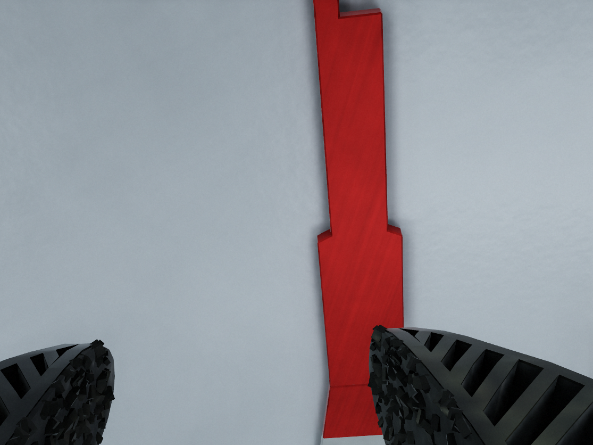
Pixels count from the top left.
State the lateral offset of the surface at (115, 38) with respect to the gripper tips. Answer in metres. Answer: Left 0.024 m.
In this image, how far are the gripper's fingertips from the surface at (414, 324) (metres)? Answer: 0.107 m.
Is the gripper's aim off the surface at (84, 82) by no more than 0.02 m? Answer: No.
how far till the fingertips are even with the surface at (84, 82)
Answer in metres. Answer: 0.079 m.
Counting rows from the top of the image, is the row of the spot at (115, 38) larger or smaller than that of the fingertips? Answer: Smaller.
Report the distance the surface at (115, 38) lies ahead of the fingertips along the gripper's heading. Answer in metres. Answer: 0.079 m.
